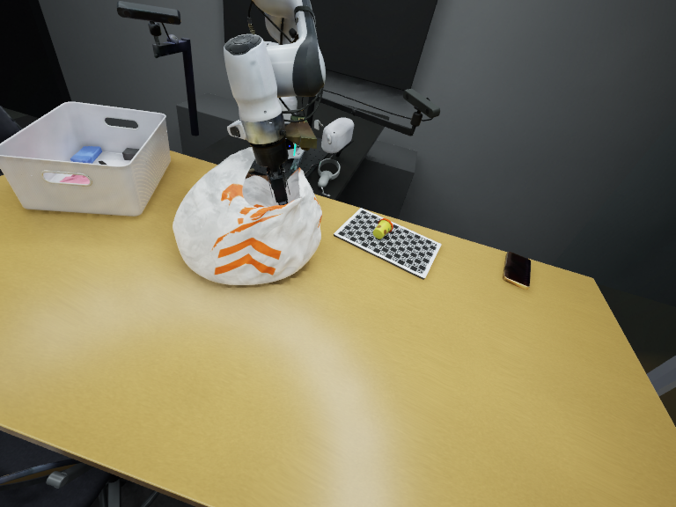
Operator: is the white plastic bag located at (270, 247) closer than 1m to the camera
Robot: yes
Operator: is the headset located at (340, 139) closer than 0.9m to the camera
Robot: no
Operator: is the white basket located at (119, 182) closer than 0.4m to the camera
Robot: no
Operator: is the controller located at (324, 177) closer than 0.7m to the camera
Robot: no
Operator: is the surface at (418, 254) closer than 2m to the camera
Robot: yes
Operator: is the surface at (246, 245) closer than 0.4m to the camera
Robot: no
